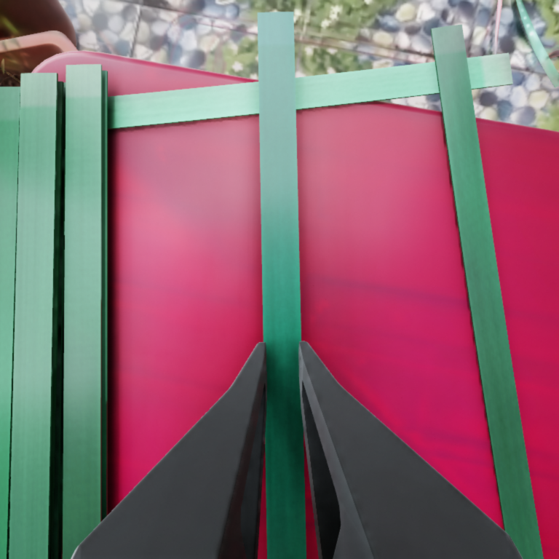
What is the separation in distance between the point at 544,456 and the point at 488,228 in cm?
10.8

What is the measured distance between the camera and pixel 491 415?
12.2cm

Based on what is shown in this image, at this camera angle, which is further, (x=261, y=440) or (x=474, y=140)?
(x=474, y=140)

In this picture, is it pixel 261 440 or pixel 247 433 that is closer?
pixel 247 433

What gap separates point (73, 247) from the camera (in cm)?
11.5

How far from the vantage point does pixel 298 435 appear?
108 mm

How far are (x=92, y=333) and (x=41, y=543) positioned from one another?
0.279 feet

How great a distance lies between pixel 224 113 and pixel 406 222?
0.101 m

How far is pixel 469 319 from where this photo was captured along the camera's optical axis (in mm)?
126

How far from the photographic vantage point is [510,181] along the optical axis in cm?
12.9

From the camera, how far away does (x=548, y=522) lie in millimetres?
122

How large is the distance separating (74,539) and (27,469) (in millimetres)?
35

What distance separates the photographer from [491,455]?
0.123 meters

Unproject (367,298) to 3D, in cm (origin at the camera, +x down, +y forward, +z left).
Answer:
(0.9, 12.6, -4.2)

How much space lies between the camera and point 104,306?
0.117 m

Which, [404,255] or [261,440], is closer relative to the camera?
[261,440]

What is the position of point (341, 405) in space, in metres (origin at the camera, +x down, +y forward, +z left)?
(0.030, 0.063, -0.015)
